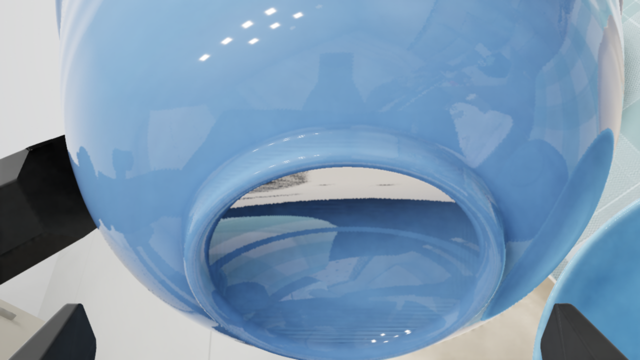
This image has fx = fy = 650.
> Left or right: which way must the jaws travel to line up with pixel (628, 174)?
Right for pixel (628, 174).
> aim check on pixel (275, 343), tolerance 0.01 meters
No
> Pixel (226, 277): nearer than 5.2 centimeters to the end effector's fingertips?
Yes
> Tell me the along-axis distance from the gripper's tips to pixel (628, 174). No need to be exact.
24 centimeters in the pointing direction.
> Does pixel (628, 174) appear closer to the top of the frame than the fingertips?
Yes.
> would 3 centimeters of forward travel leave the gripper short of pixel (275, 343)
No
